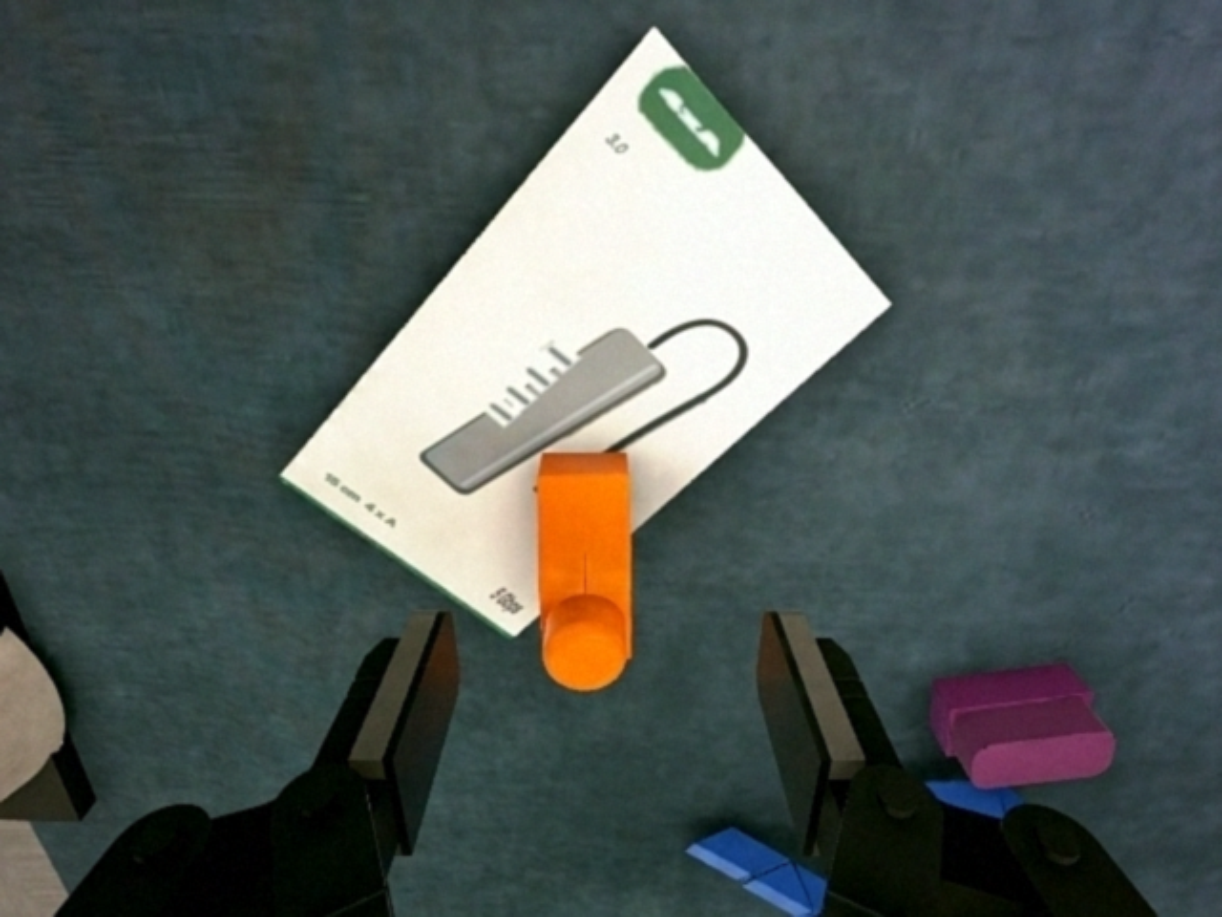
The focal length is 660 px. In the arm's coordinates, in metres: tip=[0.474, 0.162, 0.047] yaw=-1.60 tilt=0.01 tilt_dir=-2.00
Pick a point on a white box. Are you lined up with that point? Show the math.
White box: pixel (623, 314)
Spot straight below the gripper: (605, 427)
Error right in the picture ≈ 0.006 m
Error up in the picture ≈ 0.040 m
Picture right, in the arm's axes = (cos(yaw), sin(yaw)) = (cos(-1.60), sin(-1.60)) = (-0.029, -1.000)
Picture up, in the arm's axes = (-sin(yaw), cos(yaw)) = (1.000, -0.029)
Move = error right × picture right + error up × picture up = 0.006 × (-0.029, -1.000) + 0.040 × (1.000, -0.029) = (0.040, -0.007) m
Goal = tip + move = (0.474, 0.162) + (0.040, -0.007) = (0.514, 0.155) m
Distance to move = √(0.040² + (-0.007)²) = 0.041 m
Lined up (within 0.02 m)? 0.041 ≥ 0.02, so no
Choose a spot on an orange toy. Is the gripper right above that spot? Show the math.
Orange toy: pixel (579, 621)
Spot straight below the gripper: (605, 427)
Error right in the picture ≈ -0.009 m
Error up in the picture ≈ -0.044 m
Picture right, in the arm's axes = (cos(yaw), sin(yaw)) = (cos(-1.60), sin(-1.60)) = (-0.029, -1.000)
Picture up, in the arm's axes = (-sin(yaw), cos(yaw)) = (1.000, -0.029)
Move = error right × picture right + error up × picture up = -0.009 × (-0.029, -1.000) + (-0.044) × (1.000, -0.029) = (-0.044, 0.010) m
Goal = tip + move = (0.474, 0.162) + (-0.044, 0.010) = (0.430, 0.172) m
Distance to move = √((-0.044)² + 0.010²) = 0.045 m
Lined up (within 0.02 m)? 0.045 ≥ 0.02, so no
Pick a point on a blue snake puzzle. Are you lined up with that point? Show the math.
Blue snake puzzle: pixel (732, 843)
Spot straight below the gripper: (605, 427)
Error right in the picture ≈ 0.066 m
Error up in the picture ≈ -0.239 m
Picture right, in the arm's axes = (cos(yaw), sin(yaw)) = (cos(-1.60), sin(-1.60)) = (-0.029, -1.000)
Picture up, in the arm's axes = (-sin(yaw), cos(yaw)) = (1.000, -0.029)
Move = error right × picture right + error up × picture up = 0.066 × (-0.029, -1.000) + (-0.239) × (1.000, -0.029) = (-0.241, -0.059) m
Goal = tip + move = (0.474, 0.162) + (-0.241, -0.059) = (0.233, 0.103) m
Distance to move = √((-0.241)² + (-0.059)²) = 0.248 m
Lined up (within 0.02 m)? 0.248 ≥ 0.02, so no
